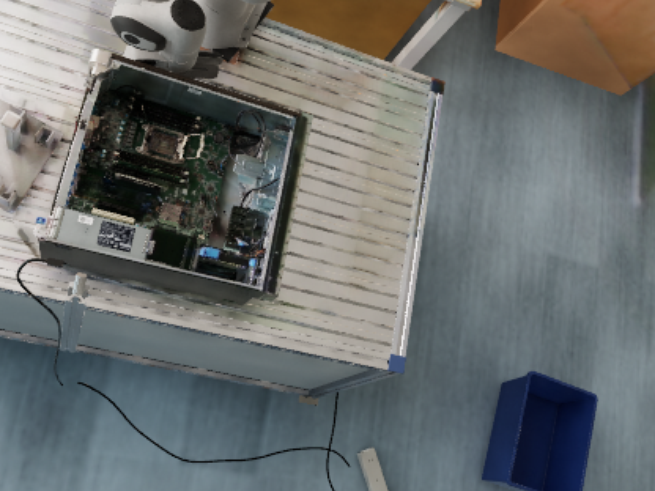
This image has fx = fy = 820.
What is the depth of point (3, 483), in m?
2.268
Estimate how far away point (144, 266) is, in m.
1.619
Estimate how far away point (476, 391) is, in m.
2.974
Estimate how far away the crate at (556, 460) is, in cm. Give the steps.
Physical size ≈ 34.8 cm
Opposite edges: (493, 425), (590, 446)
Size in pixels = √((590 − 493)² + (446 − 425)²) = 99 px
Depth = focal length × physical size / size in pixels = 820 × 34.8 / 99 = 288.2 cm
